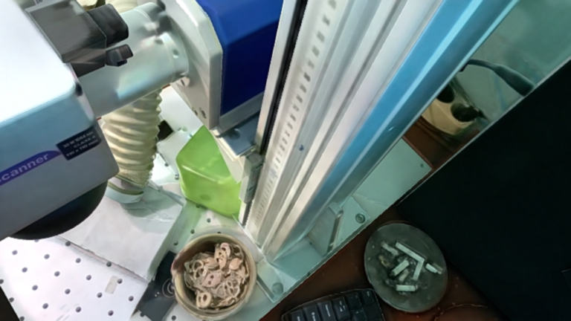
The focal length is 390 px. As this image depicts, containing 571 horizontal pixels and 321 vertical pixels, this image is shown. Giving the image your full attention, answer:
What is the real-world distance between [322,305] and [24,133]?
0.405 m

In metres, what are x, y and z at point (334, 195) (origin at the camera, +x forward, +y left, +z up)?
(0.375, -0.047, -0.034)

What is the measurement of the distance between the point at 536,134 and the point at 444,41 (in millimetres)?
241

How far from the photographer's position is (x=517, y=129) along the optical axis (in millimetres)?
374

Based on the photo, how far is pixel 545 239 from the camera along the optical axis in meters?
0.424

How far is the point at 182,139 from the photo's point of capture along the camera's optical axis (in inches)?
22.29

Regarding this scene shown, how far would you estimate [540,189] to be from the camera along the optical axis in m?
0.393

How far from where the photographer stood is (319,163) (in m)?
0.258

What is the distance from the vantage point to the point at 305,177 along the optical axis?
0.289m

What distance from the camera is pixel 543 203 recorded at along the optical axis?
399 mm

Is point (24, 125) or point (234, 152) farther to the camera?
point (234, 152)

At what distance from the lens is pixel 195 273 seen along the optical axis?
0.460 meters

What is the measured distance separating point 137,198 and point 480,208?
41.2 centimetres

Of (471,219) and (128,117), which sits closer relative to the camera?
(128,117)

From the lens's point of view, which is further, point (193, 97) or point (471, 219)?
point (471, 219)

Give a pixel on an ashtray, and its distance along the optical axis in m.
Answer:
(384,286), 0.530 m

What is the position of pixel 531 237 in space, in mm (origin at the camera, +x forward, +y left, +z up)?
(436, -277, -87)
